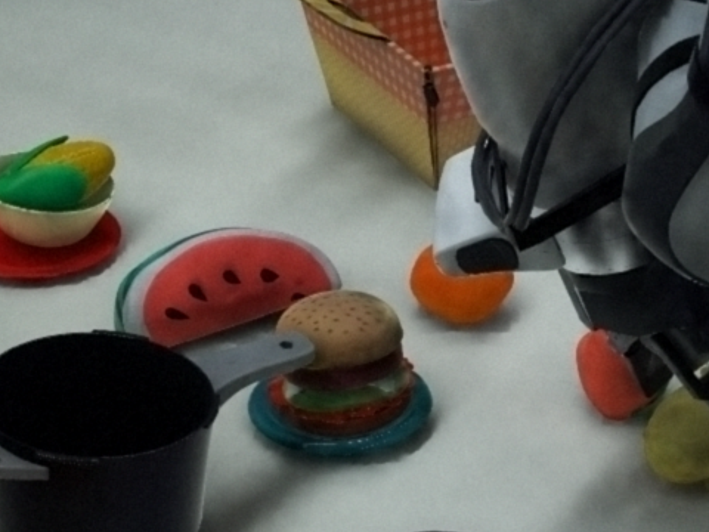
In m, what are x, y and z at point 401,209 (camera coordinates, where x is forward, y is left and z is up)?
(1.478, -0.030, 0.036)

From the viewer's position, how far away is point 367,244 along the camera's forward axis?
1437mm

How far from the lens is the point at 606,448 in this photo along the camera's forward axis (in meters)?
1.249

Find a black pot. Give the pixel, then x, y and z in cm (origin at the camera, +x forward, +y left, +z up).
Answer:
[141,411], at (119.9, 10.9, -7.5)

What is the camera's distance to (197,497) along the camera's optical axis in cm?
114.1

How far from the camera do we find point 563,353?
4.370 ft

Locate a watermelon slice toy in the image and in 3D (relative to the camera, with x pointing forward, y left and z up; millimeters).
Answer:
(254, 274), at (1335, 57, -5)

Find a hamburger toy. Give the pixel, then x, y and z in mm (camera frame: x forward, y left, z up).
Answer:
[355,324], at (1221, 0, -31)

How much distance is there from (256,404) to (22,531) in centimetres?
18.4

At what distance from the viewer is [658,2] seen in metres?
0.973

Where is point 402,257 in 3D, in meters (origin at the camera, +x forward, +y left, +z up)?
(1.424, -0.029, 0.005)

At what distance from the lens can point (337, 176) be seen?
4.967 feet

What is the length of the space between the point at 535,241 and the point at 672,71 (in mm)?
121

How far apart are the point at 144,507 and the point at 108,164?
353 mm

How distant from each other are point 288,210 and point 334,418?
0.278 meters

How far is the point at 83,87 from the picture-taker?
5.301 feet

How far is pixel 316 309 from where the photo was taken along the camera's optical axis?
123.4 centimetres
